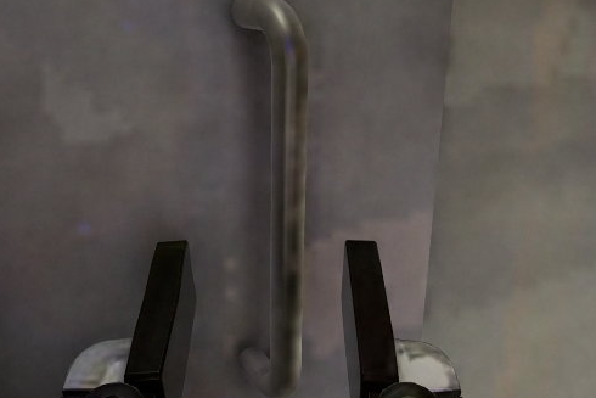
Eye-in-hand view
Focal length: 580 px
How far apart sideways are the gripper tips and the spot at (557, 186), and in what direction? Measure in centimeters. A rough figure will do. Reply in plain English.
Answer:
Around 12 cm right.
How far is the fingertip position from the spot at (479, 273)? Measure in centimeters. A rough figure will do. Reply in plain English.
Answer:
My estimate: 13 cm.
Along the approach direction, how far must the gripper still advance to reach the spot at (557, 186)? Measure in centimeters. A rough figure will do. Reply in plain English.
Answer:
Roughly 9 cm.
